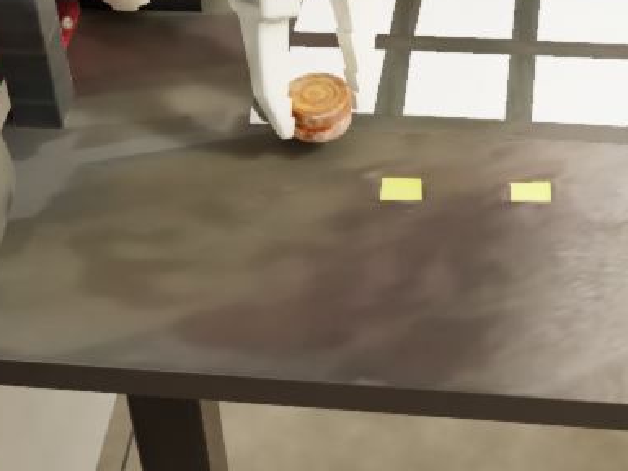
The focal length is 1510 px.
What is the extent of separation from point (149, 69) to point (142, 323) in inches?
6.97

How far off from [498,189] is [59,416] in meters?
0.773

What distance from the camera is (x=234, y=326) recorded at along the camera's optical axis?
2.128ft

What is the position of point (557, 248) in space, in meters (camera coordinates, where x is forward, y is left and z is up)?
(0.671, -0.107, -0.006)

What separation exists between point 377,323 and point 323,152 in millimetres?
113

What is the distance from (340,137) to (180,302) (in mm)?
127

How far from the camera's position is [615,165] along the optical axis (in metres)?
0.708

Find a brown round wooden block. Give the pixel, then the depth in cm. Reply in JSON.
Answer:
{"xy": [328, 110], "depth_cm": 70.1}

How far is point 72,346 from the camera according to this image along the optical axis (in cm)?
64.5

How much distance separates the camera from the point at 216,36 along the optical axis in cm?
79.4

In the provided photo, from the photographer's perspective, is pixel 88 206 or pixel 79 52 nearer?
pixel 88 206

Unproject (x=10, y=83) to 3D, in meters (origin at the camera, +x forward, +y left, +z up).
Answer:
(0.731, 0.148, 0.074)

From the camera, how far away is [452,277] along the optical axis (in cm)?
66.2

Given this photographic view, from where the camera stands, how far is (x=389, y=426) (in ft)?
5.037

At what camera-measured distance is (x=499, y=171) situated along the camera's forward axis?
709mm

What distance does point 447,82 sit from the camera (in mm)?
757
